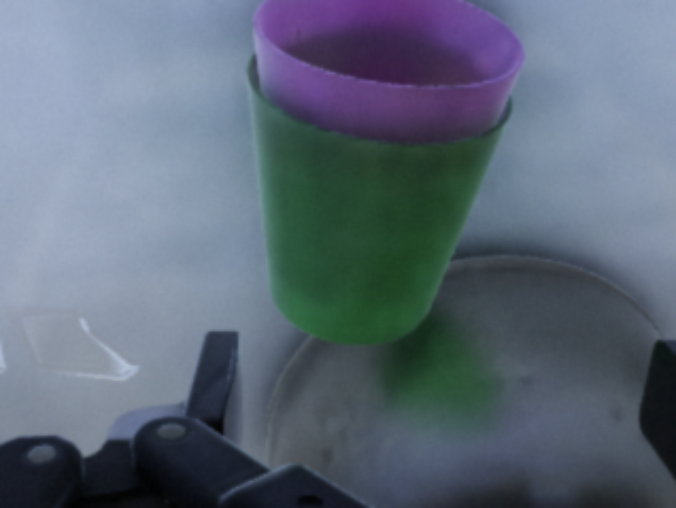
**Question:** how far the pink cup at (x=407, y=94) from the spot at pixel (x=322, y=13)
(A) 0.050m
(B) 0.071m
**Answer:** B

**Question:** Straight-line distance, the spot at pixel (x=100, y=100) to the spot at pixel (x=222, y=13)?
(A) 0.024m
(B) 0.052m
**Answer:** B

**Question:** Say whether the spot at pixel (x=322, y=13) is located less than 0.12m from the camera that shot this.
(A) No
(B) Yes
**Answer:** A

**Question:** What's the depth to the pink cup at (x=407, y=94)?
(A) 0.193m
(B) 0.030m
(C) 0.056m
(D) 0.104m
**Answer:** A

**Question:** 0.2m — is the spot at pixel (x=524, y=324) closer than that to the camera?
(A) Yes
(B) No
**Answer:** B

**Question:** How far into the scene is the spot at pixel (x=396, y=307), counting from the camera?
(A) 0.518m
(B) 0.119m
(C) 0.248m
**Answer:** C

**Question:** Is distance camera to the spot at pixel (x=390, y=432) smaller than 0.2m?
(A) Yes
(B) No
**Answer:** B

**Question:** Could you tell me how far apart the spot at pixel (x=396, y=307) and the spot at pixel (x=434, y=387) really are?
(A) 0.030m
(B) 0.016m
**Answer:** A

